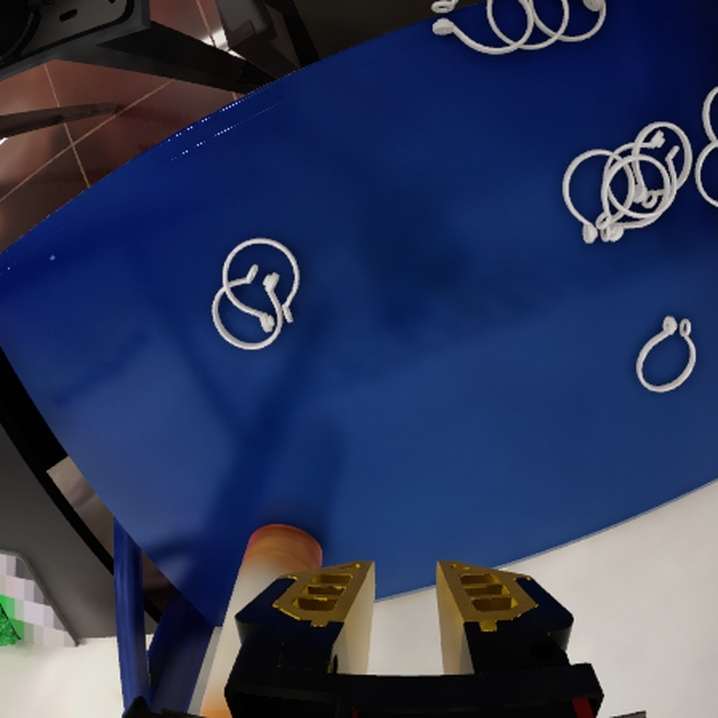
Of the white plastic curtain ring located at [218, 324] and the open white curtain ring located at [444, 24], which is nearer to your fingertips?
a) the white plastic curtain ring
b) the open white curtain ring
Answer:
a)
L/R offset to point [601, 443] from the tips?
a) 14.3 centimeters to the left
b) 14.3 centimeters to the right
Answer:
b)
How far is point [512, 197] from the fingertips, broken down into sideways, up-down and forward-back?
a) 6.1 centimeters to the left / 13.9 centimeters up / 14.5 centimeters forward
b) 6.1 centimeters to the left / 13.9 centimeters down / 14.5 centimeters forward
c) 6.1 centimeters to the right / 13.9 centimeters up / 14.5 centimeters forward
d) 6.1 centimeters to the right / 13.9 centimeters down / 14.5 centimeters forward
Answer:
c)
Sideways, where's point [617, 425] compared to the fingertips?
a) 15.3 centimeters to the right
b) 15.3 centimeters to the left
Answer:
a)
Please report the distance between the lens and point [601, 443].
a) 17.5 centimeters
b) 34.4 centimeters
Answer:
b)
By how much should the gripper move forward to bring its tips level with point [617, 425]?
a) 26.6 centimeters
b) 39.7 centimeters
c) 17.9 centimeters
Answer:
c)
